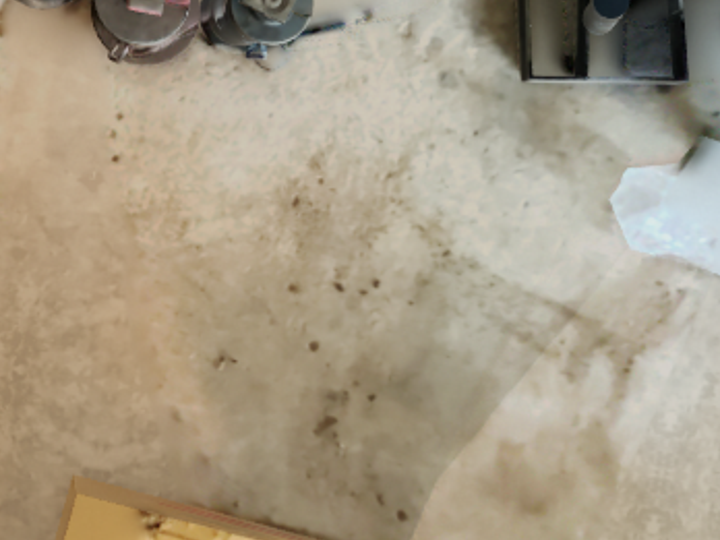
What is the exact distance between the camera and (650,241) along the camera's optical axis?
298.6 cm

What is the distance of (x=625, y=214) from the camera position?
9.762ft

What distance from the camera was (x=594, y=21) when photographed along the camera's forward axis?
8.911ft

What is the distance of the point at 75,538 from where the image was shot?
263.2 cm

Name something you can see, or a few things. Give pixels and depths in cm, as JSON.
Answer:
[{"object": "white sheet", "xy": [669, 210], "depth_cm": 298.1}]

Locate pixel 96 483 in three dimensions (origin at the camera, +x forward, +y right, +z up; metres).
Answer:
(2.820, -0.379, -0.307)

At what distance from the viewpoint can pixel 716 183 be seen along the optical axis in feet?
9.79

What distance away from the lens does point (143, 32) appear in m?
2.62

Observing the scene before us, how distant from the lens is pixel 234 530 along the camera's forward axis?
271.7 centimetres

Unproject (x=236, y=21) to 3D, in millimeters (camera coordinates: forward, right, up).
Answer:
(2653, -166, 336)

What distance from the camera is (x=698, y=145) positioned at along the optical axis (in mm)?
2976
